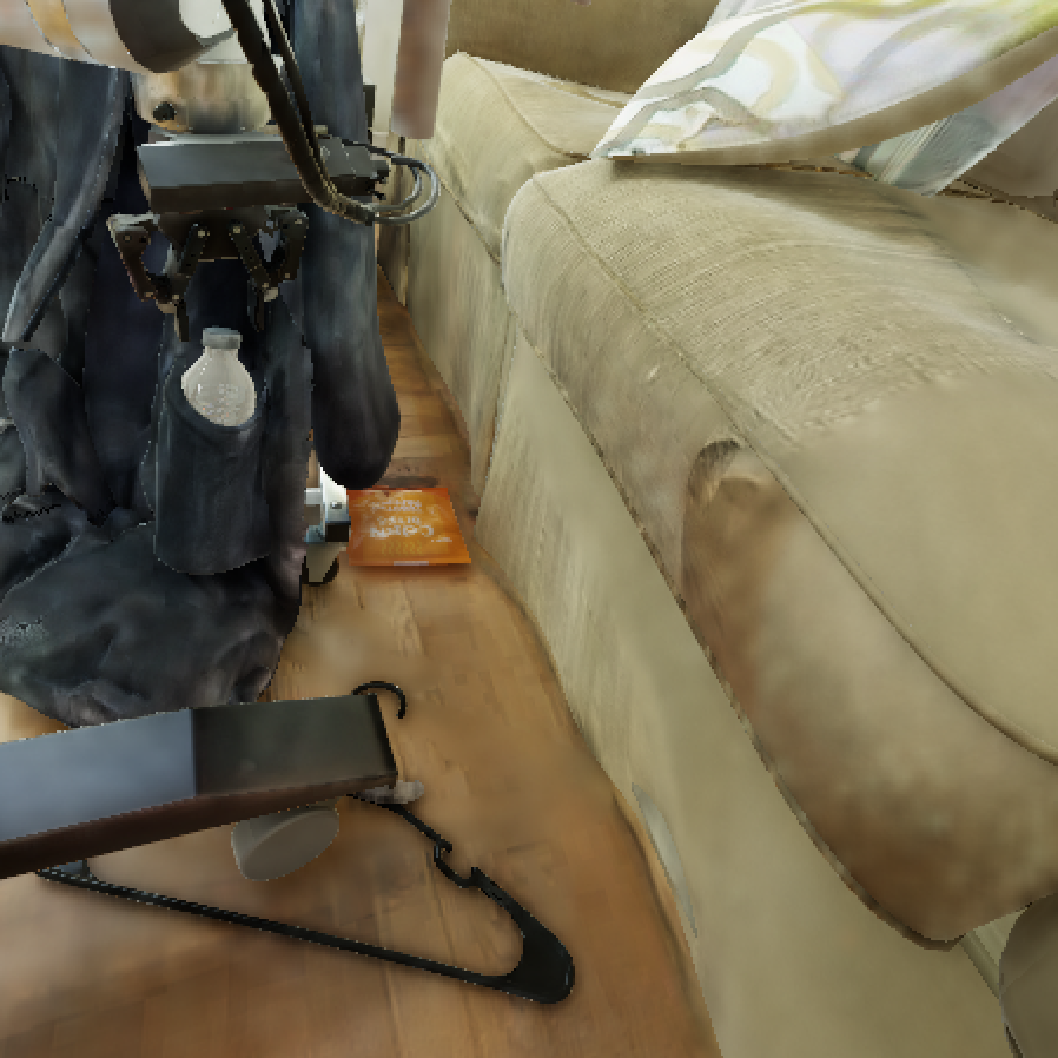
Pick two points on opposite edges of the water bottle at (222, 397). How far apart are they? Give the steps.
Actual size: about 6.5 cm
Edges: (202, 354), (235, 425)
Size in pixels = sqrt((235 - 202)^2 + (425 - 354)^2) = 78 px
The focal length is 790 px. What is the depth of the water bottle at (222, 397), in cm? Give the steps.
Distance from the camera = focal length * actual size / size in pixels = 790 * 6.5 / 78 = 65.8 cm
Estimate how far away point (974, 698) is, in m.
0.28
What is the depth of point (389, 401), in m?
0.78
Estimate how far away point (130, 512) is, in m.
0.73
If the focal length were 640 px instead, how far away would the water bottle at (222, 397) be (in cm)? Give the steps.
Distance from the camera = focal length * actual size / size in pixels = 640 * 6.5 / 78 = 53.3 cm
